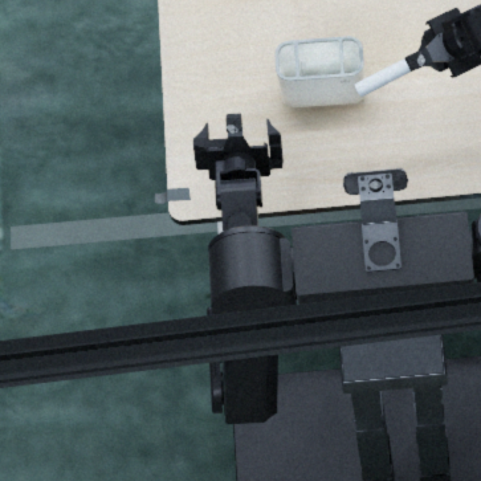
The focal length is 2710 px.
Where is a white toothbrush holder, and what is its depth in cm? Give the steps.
Location: (302, 80)
Opposite edges: (277, 75), (364, 68)
Apparent size = √((364 − 277)² + (75 − 68)²) = 87 px
Physical size ≈ 14.9 cm
Depth = focal length × physical size / apparent size = 2710 × 14.9 / 87 = 464.1 cm
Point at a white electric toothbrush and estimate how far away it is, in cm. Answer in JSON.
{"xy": [384, 73], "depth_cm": 449.9}
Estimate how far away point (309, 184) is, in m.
4.639
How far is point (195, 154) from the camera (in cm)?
451.6
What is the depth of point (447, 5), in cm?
478.1
